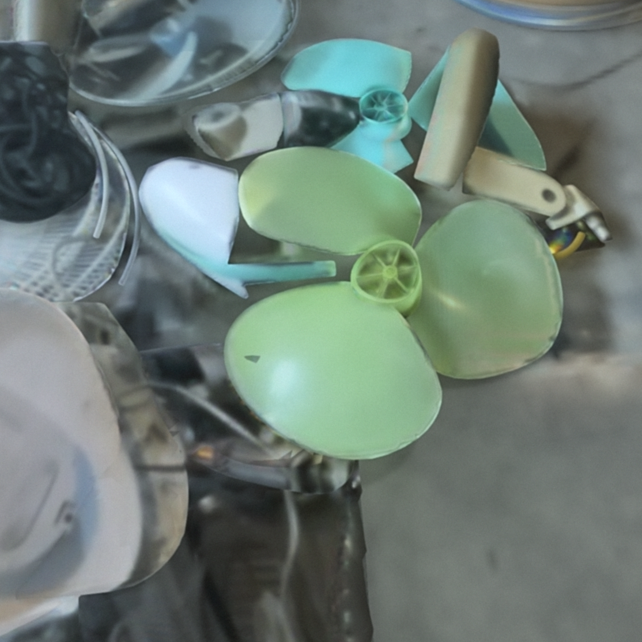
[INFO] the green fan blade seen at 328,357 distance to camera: 0.627 m.
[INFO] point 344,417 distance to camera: 0.582 m.
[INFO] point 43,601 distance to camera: 0.525 m.
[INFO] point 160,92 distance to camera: 0.841 m.
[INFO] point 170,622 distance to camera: 0.555 m.
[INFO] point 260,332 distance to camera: 0.675 m.
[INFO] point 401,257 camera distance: 0.675 m.
